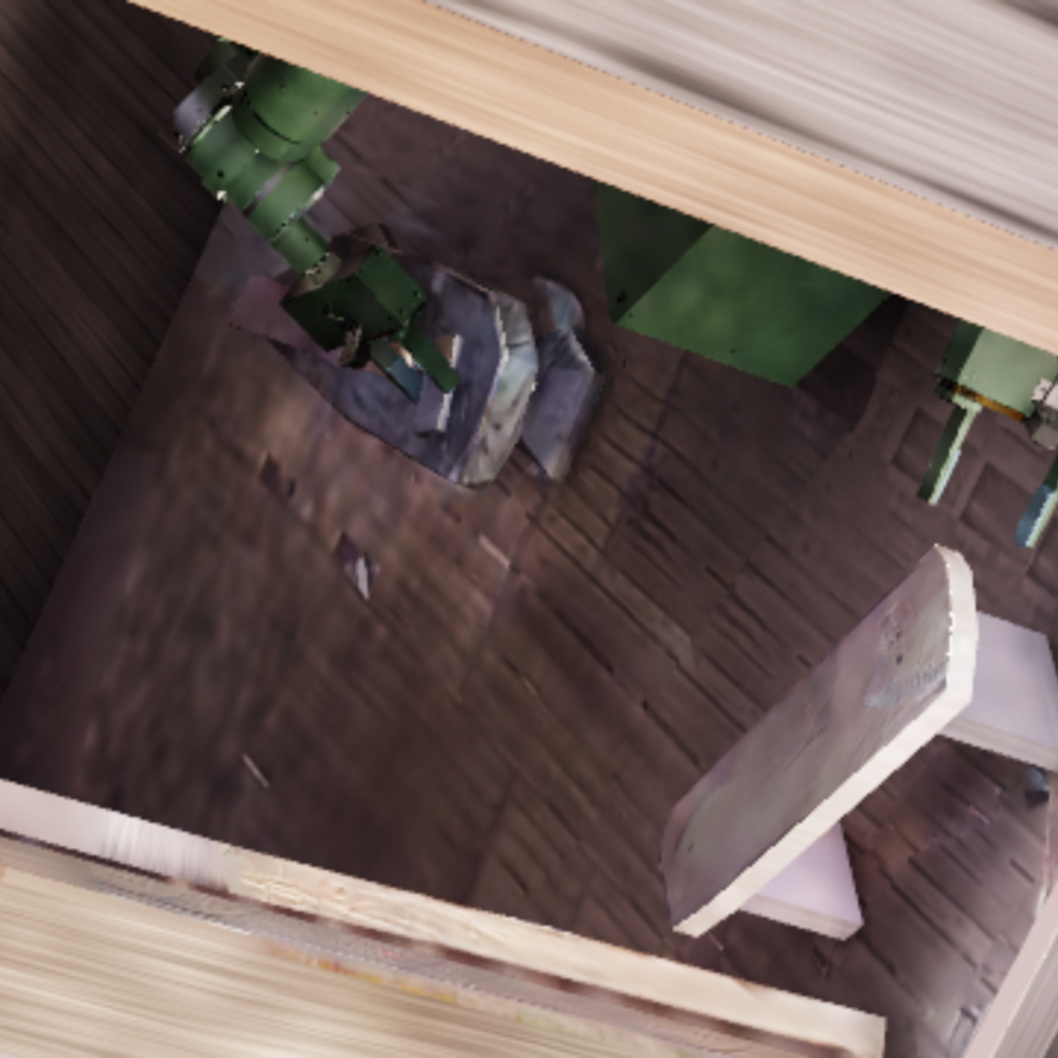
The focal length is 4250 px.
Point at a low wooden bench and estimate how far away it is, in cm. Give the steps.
Location: (889, 692)
Endpoints: (745, 910), (1026, 629)
Size in pixels = sqrt((1026 - 745)^2 + (910 - 629)^2) = 397 px
True size ≈ 32.9 cm
Distance from the camera = focal length * true size / size in pixels = 4250 * 32.9 / 397 = 352.2 cm
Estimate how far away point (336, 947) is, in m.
3.13
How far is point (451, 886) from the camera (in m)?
4.14
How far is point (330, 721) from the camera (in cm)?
446.2
